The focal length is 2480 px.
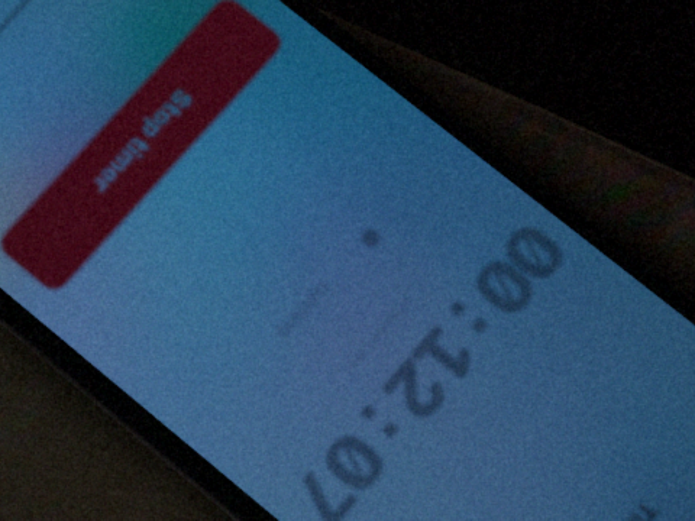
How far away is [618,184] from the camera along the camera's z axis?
42.0cm

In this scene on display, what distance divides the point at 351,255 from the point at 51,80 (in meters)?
0.059

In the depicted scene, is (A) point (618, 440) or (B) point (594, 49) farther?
(B) point (594, 49)

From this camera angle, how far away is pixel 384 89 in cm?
41.4

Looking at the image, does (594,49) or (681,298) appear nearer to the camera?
(681,298)

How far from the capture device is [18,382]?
411mm

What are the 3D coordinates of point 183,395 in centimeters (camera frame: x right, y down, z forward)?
(-2.6, 2.2, 39.9)

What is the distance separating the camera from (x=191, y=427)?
0.397 metres

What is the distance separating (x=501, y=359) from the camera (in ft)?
1.313

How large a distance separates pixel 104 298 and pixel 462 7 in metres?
0.781

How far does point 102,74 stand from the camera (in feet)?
1.361

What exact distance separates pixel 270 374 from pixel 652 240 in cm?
7.0

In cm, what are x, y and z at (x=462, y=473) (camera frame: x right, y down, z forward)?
(1.8, 3.4, 39.5)

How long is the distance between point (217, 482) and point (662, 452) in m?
0.071

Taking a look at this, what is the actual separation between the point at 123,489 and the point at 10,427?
2.2cm

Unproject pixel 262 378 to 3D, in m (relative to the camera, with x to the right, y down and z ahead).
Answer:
(-0.014, 0.019, 0.399)

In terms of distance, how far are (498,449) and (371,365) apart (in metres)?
0.025

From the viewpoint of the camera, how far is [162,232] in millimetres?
407

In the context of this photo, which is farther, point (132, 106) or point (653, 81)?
point (653, 81)

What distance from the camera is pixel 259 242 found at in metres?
0.406

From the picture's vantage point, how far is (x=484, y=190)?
408 millimetres
